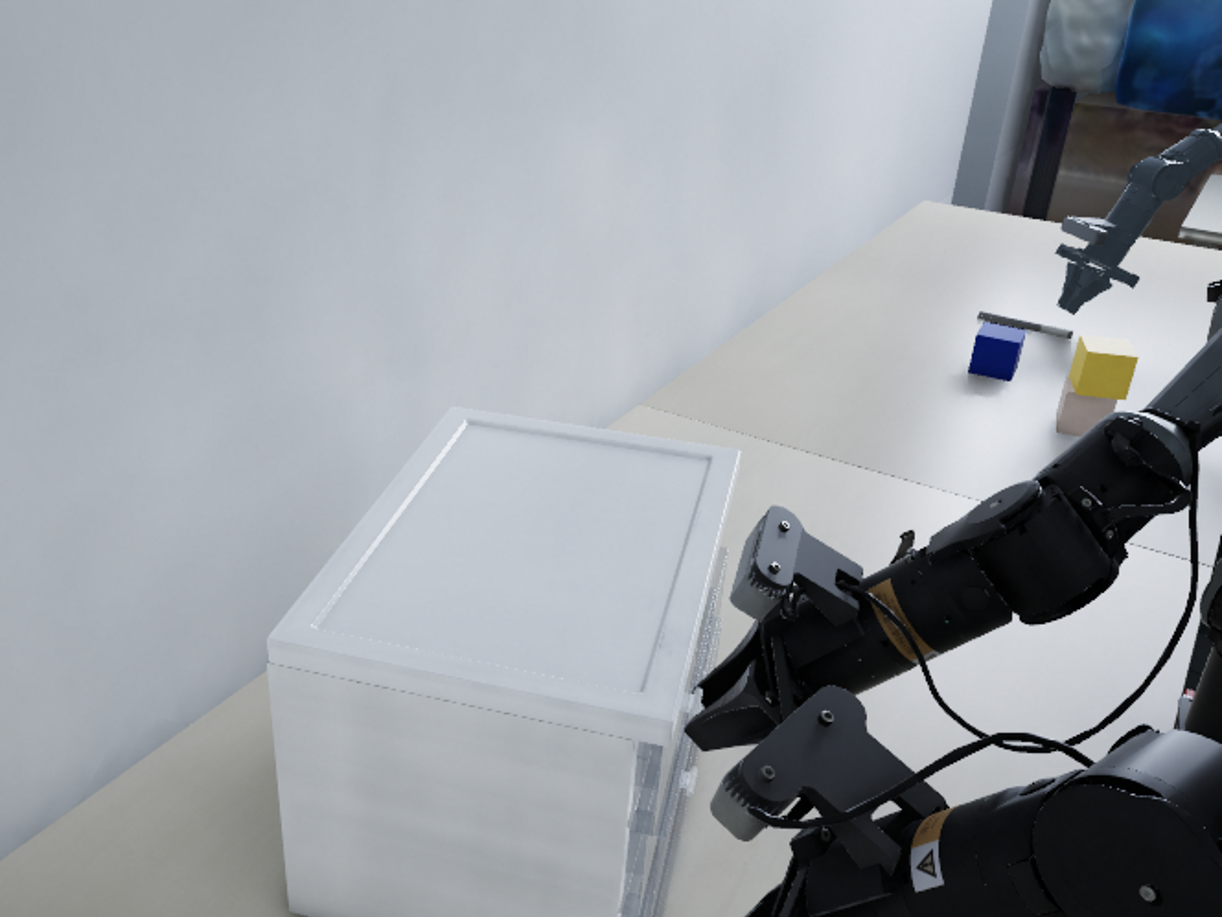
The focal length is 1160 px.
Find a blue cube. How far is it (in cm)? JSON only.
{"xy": [996, 341], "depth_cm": 165.2}
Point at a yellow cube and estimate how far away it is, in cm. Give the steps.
Position in the image: (1097, 361)
Endpoints: (1071, 363), (1135, 371)
Span in pixels = √((1135 - 1071)² + (371 - 363)²) = 64 px
Real span ≈ 7.8 cm
Distance from the camera = focal length · real span / span in pixels = 1160 · 7.8 / 64 = 141.4 cm
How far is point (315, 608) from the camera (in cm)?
72.9
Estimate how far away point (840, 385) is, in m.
1.637
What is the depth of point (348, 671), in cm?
69.2
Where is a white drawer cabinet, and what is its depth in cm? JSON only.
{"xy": [514, 789], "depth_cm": 69.7}
